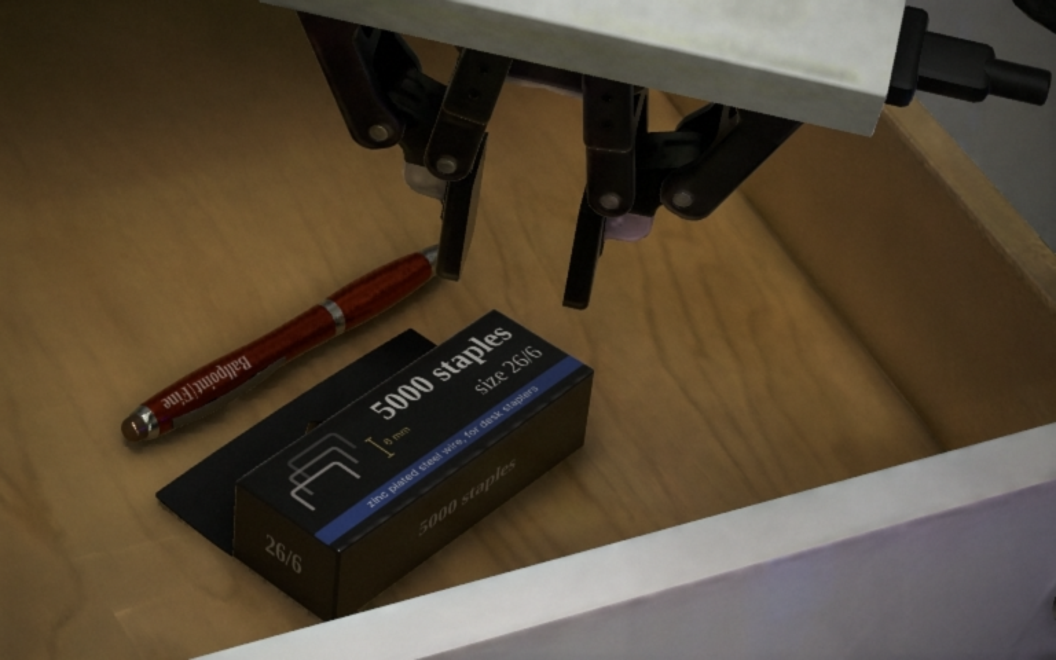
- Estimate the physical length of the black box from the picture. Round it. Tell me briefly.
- Somewhere around 11 cm.
